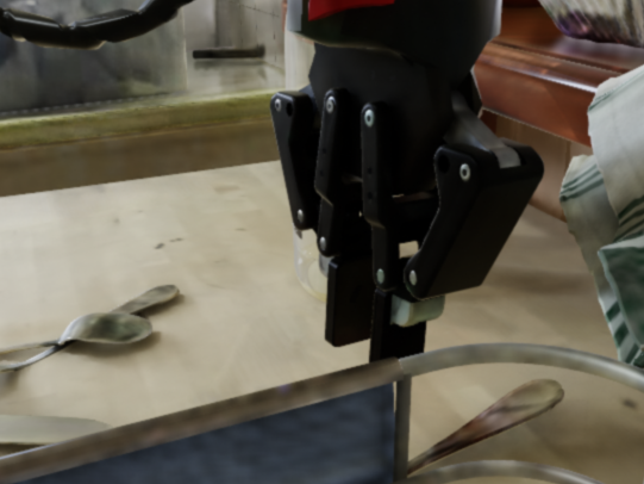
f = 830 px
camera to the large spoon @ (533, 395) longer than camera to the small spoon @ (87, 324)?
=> No
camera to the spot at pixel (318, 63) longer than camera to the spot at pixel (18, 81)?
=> No
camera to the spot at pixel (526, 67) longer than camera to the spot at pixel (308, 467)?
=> Yes
